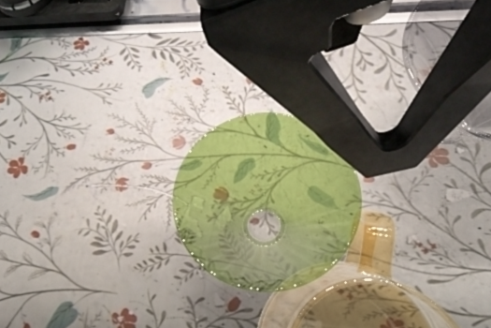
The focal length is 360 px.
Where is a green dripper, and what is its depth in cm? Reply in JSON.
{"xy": [311, 221], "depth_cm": 21.0}
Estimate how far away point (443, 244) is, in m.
0.237
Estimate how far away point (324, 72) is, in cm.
7.1
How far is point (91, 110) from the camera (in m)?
0.315
